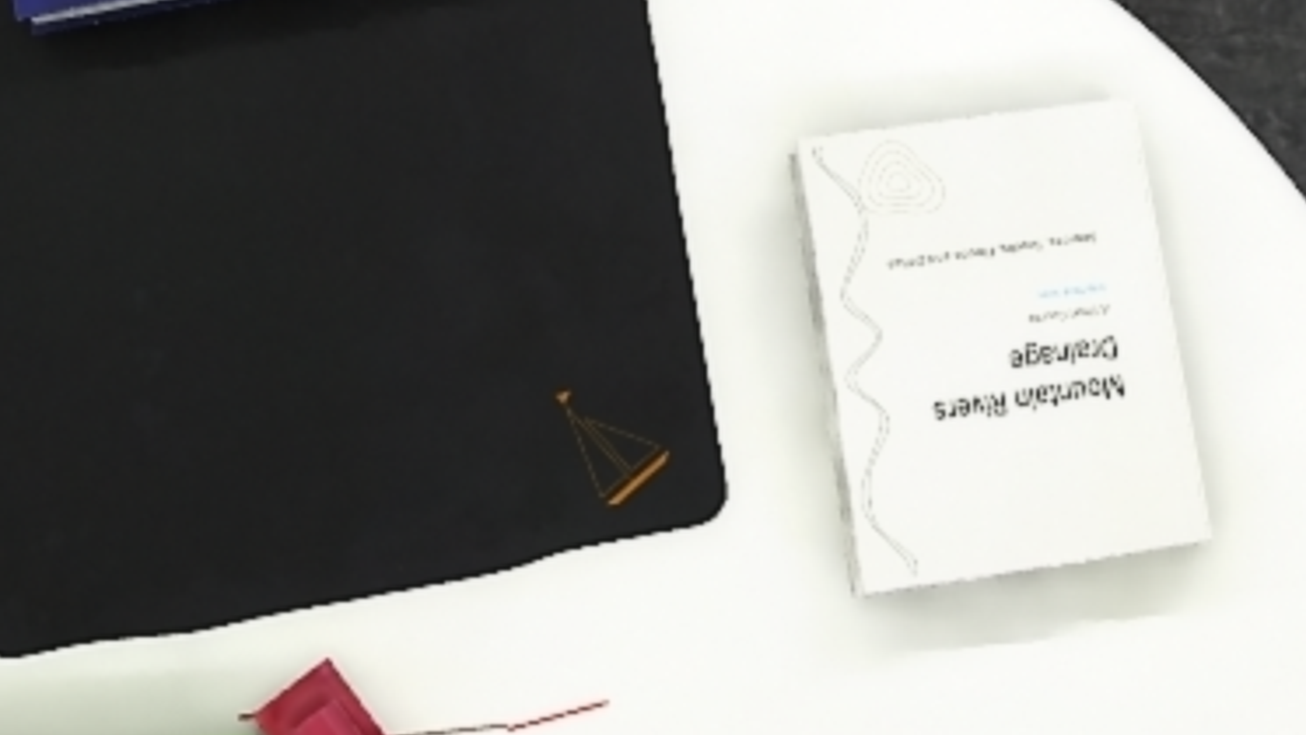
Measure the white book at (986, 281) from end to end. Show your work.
Actual size: about 23.5 cm
Opposite edges: (961, 119), (1032, 569)
Apparent size = sqrt((1032 - 961)^2 + (569 - 119)^2) = 456 px
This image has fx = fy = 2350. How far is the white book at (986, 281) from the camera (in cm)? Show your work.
Depth = focal length * actual size / apparent size = 2350 * 23.5 / 456 = 121.1 cm
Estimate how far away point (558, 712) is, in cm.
117.2
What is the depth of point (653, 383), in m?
1.218
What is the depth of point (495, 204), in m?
1.231
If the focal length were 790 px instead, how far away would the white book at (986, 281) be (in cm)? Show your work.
Depth = focal length * actual size / apparent size = 790 * 23.5 / 456 = 40.7 cm
